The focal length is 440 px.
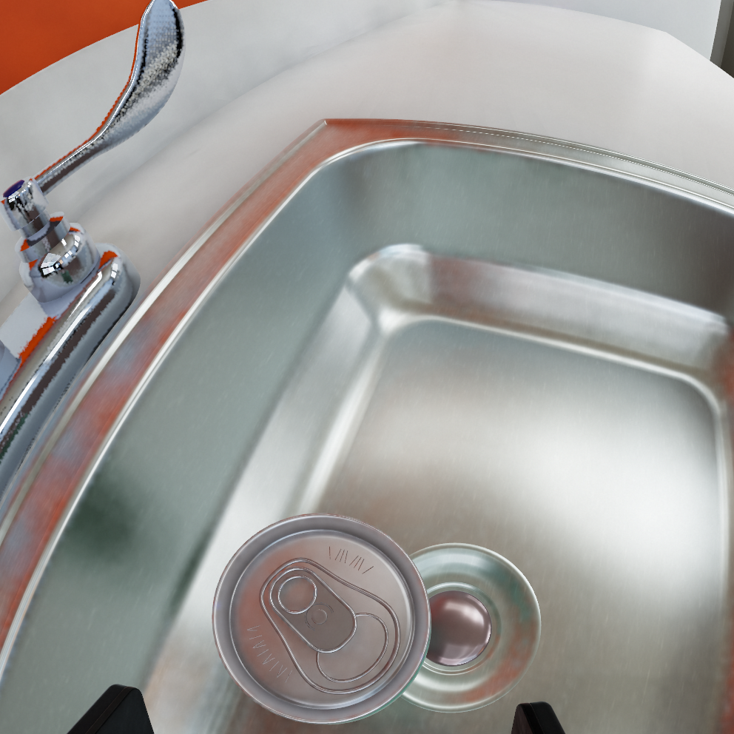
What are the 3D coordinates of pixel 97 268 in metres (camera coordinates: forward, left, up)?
(0.155, 0.109, 0.042)

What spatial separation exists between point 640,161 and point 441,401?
0.187 meters

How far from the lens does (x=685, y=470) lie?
19.9 centimetres

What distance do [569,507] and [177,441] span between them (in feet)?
0.610

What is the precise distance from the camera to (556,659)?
156 millimetres

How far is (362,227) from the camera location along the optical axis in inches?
10.66

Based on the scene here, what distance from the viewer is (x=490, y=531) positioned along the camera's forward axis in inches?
7.89

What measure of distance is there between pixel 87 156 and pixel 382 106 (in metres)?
0.210

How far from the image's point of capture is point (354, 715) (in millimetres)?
77

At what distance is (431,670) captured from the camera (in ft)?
0.546

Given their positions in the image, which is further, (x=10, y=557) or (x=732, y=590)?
(x=732, y=590)

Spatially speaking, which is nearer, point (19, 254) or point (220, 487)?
point (19, 254)

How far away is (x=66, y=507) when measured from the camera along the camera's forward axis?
0.366 ft

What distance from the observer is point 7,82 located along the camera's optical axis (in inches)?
6.52

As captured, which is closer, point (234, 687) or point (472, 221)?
point (234, 687)

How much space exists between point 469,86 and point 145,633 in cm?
40.9

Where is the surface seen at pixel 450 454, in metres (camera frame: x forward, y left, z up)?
(0.227, -0.044, -0.046)
